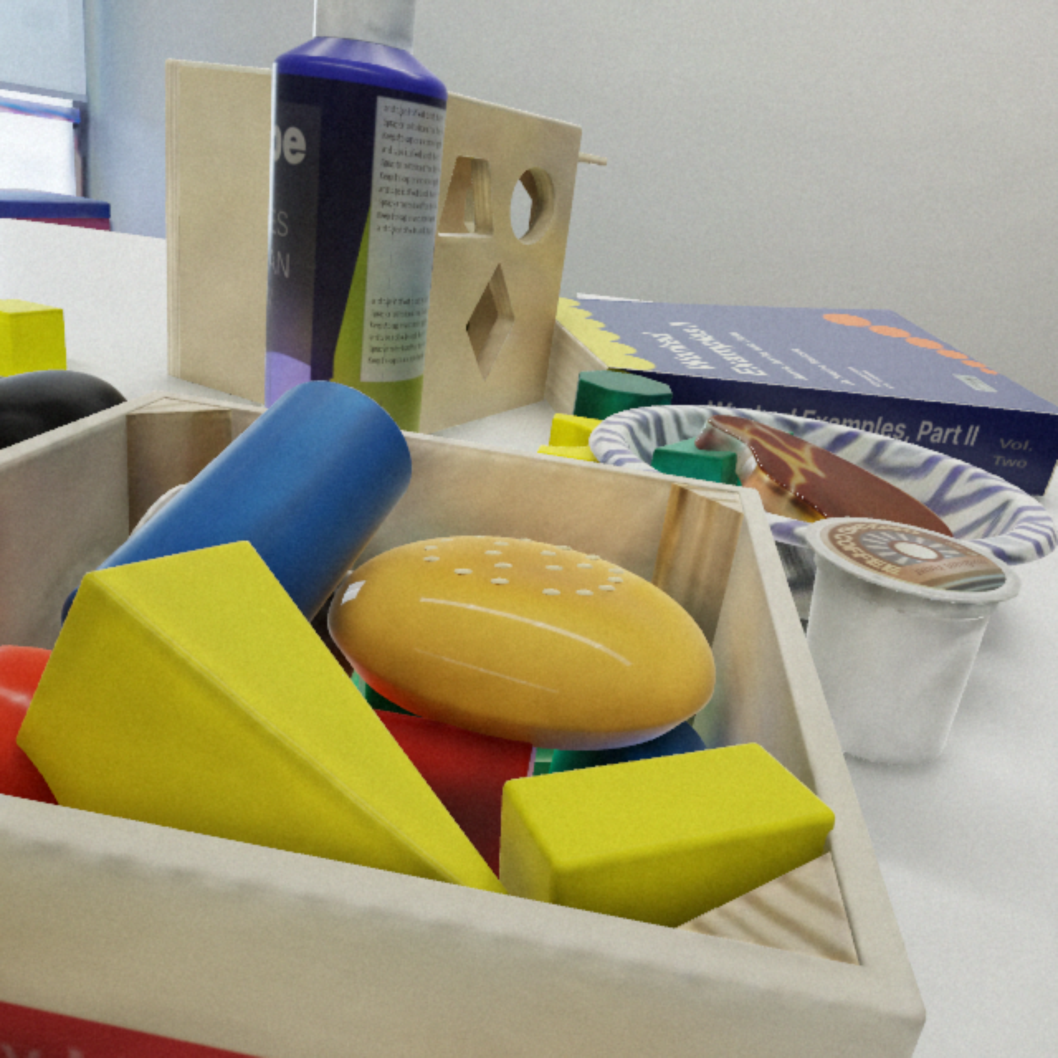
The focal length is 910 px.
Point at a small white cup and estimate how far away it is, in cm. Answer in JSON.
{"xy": [911, 637], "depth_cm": 19.9}
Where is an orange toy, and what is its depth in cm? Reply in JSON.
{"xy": [468, 650], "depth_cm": 13.1}
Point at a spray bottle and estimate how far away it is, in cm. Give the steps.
Position in the image: (364, 290)
Endpoints: (268, 226), (434, 240)
Size in the image = √((434 − 268)² + (240 − 226)²) = 167 px
Actual size ≈ 4.8 cm
Distance from the camera = focal length × actual size ÷ size in the image = 910 × 4.8 ÷ 167 = 26.2 cm
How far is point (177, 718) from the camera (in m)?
0.09
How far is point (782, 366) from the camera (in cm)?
45.0
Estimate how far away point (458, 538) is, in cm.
16.9
